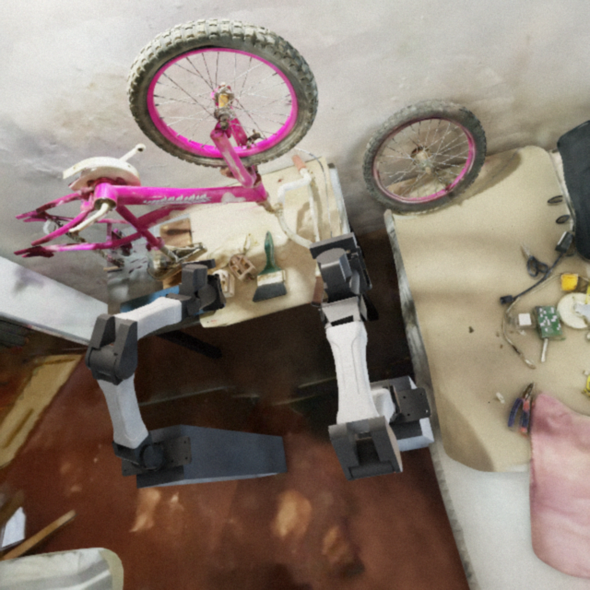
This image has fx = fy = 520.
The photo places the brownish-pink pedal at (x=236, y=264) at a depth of 1.59 meters.
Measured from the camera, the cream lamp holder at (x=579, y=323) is 1.54 meters away.
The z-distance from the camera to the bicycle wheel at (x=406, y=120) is 1.52 meters.
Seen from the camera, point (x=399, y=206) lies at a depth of 1.74 meters.
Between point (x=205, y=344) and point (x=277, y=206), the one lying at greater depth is point (x=205, y=344).
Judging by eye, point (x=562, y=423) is 1.46 meters from the camera.
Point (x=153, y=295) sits 1.61 meters from the camera.
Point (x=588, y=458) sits 1.38 meters from the camera.
